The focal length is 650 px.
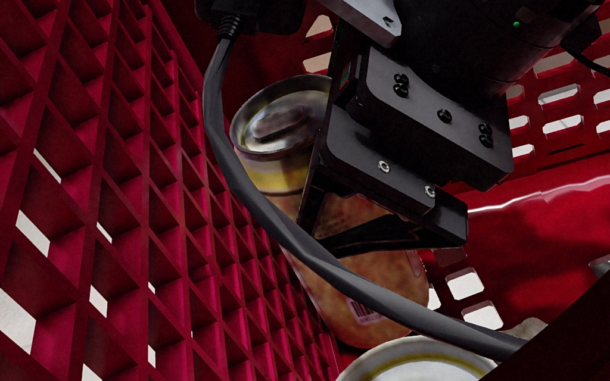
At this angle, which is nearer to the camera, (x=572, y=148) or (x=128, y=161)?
(x=128, y=161)

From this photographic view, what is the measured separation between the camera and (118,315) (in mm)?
155

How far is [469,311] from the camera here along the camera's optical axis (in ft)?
1.230

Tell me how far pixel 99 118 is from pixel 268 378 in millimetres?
111

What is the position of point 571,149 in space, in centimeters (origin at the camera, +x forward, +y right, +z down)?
(39.8, 16.2, -2.5)

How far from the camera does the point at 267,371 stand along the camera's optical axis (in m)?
0.244

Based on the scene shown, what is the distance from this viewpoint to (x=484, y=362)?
0.577 feet

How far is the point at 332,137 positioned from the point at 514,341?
0.115 m

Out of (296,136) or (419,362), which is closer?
(419,362)

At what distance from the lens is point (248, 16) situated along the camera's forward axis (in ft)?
0.738

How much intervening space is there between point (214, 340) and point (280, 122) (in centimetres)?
12.4

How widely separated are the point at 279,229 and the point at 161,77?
0.146 metres

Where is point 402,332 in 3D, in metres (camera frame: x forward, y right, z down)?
(0.361, 0.054, 0.078)

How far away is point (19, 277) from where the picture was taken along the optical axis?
12.1 centimetres

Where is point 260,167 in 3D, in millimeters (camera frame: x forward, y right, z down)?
(286, -19, -10)

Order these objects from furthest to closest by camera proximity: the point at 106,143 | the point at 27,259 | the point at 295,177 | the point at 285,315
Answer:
the point at 285,315, the point at 295,177, the point at 106,143, the point at 27,259

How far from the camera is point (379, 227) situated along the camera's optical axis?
0.271m

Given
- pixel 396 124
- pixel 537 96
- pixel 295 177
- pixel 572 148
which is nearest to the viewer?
pixel 396 124

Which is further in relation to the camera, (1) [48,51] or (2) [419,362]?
(2) [419,362]

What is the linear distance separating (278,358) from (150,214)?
0.296 feet

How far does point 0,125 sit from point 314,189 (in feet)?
0.482

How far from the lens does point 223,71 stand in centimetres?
20.9

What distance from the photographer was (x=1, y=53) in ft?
0.463
